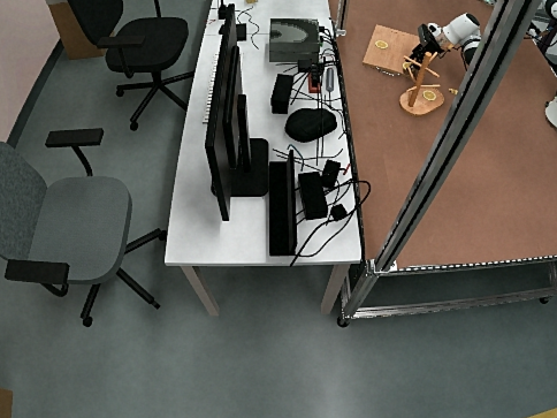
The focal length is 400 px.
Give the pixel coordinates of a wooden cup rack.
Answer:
[412,107]

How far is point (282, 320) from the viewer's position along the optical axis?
1.827m

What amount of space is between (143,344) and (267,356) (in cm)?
58.8

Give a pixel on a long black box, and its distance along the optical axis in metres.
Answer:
[288, 236], 1.179 metres

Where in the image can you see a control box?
(305,43)

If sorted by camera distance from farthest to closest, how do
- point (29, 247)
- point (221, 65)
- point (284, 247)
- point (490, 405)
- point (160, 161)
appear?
point (160, 161), point (490, 405), point (29, 247), point (284, 247), point (221, 65)

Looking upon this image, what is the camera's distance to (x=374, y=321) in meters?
1.816

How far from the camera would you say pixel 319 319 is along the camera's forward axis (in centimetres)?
182.8

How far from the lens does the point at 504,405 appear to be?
1.566 meters

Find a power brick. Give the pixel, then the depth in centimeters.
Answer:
(282, 88), 144.9 centimeters

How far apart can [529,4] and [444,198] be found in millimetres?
969

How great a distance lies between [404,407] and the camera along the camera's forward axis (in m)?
1.606

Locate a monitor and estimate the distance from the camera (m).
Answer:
(234, 153), 1.047 m

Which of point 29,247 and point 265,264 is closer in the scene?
point 265,264

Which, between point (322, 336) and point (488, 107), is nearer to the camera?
point (488, 107)

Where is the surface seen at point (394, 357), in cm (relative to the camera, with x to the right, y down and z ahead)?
(52.4, 69.7, 172.6)

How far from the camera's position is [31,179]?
1.518 meters

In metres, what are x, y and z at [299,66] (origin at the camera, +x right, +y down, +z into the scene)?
(0.082, -0.587, 1.581)

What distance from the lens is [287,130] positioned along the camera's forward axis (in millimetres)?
1395

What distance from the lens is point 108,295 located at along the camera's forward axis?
73.84 inches

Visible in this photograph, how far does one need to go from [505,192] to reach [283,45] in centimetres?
105.1

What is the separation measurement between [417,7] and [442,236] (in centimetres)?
139.0
